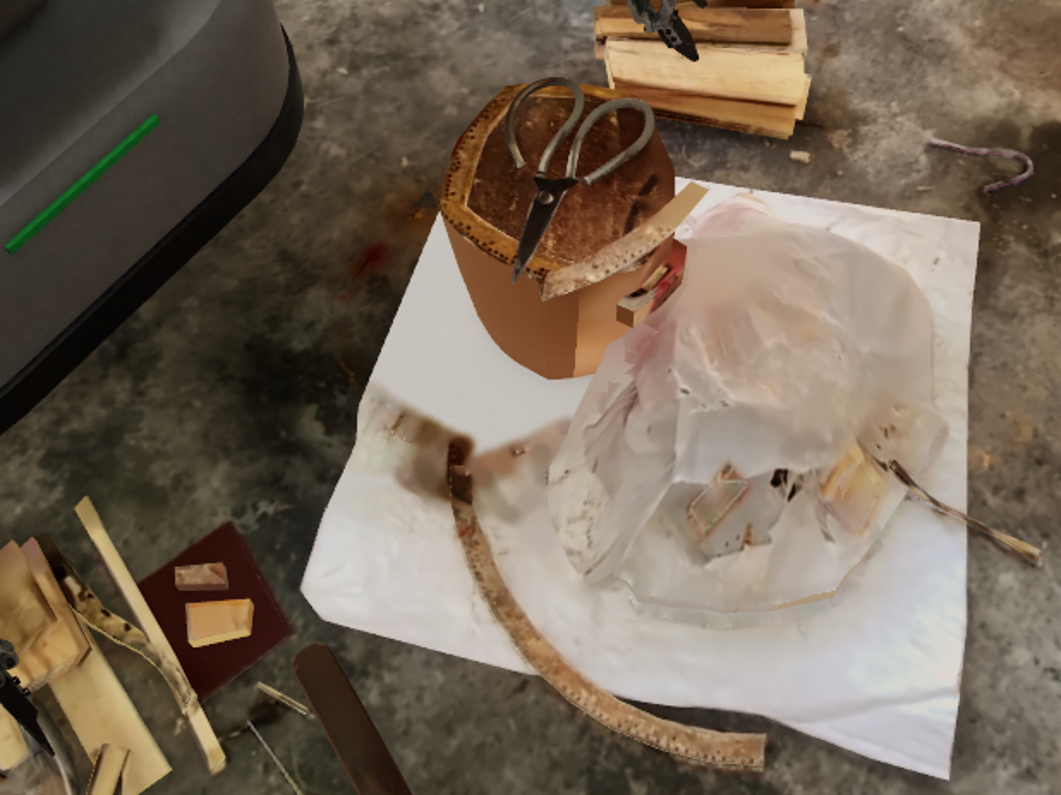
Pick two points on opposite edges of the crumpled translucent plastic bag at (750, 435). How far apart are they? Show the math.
True size ~ 34.1 cm
Opposite edges: (668, 605), (847, 237)
Apparent size = sqrt((847 - 668)**2 + (605 - 237)**2) = 409 px
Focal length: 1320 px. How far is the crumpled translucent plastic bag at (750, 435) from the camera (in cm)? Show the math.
Depth = focal length * true size / apparent size = 1320 * 34.1 / 409 = 110.1 cm
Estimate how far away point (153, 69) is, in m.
1.037
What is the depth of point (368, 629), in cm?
106.0
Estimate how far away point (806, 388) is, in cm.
103.3
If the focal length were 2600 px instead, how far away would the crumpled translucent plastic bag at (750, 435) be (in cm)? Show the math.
Depth = focal length * true size / apparent size = 2600 * 34.1 / 409 = 216.8 cm
